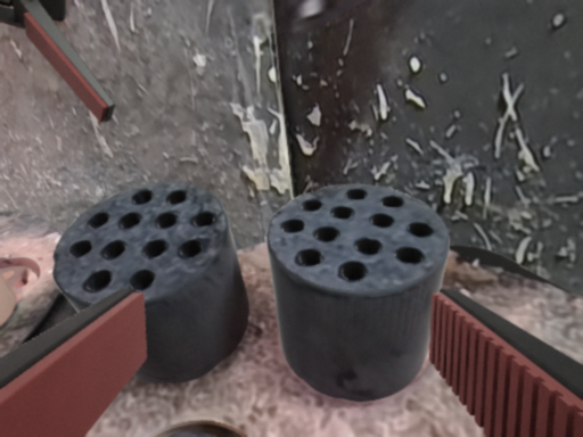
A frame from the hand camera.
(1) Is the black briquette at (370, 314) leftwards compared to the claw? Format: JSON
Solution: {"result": false}
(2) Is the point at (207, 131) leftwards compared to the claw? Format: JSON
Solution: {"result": true}
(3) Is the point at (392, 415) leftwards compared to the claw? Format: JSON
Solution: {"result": false}
